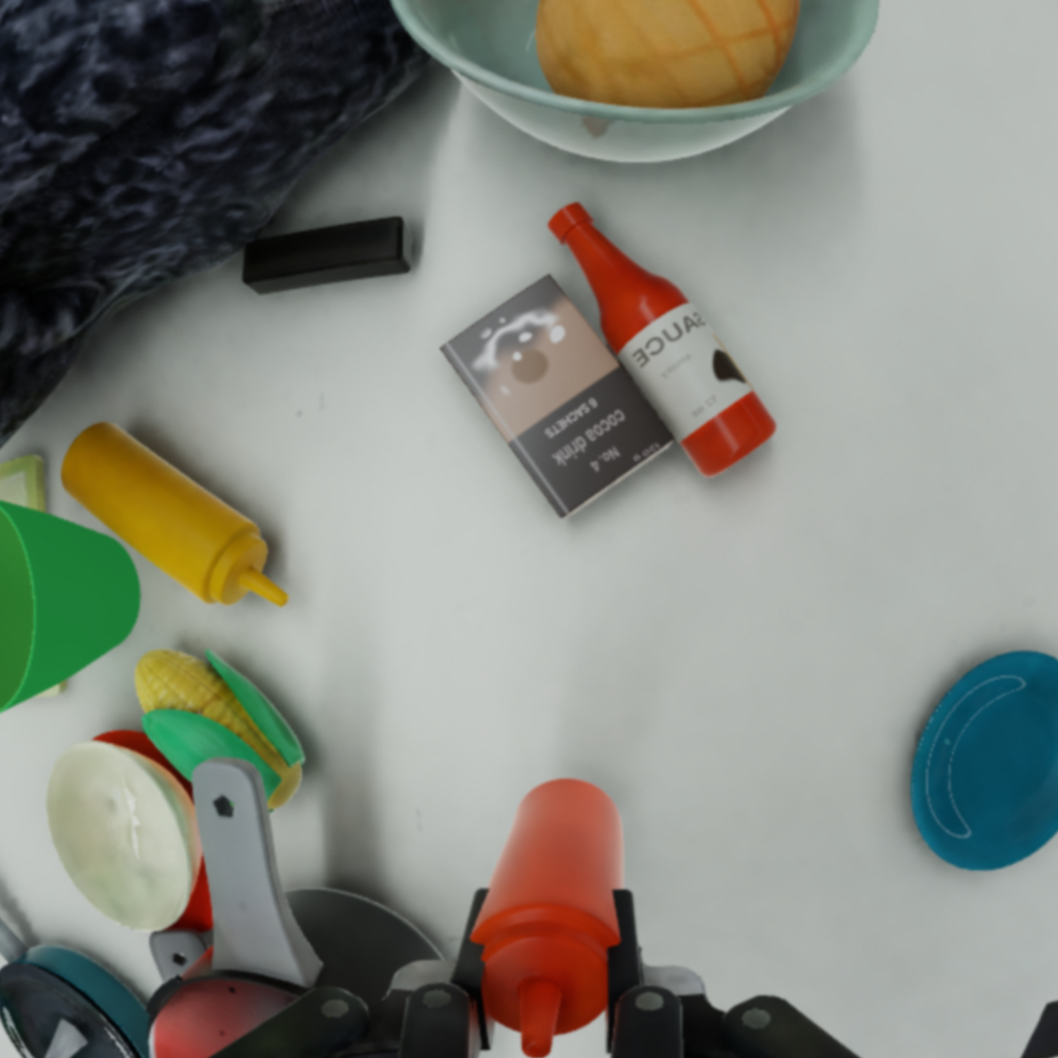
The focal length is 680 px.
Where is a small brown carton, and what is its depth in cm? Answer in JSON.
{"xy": [553, 406], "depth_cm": 22.6}
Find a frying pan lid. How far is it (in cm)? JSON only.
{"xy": [84, 1036], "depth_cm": 22.3}
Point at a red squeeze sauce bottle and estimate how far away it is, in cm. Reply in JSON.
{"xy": [548, 859], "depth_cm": 14.6}
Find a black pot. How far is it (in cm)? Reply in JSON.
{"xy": [365, 938], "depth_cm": 21.3}
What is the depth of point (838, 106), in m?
0.244
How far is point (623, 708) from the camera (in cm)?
24.9
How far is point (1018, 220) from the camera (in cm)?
24.7
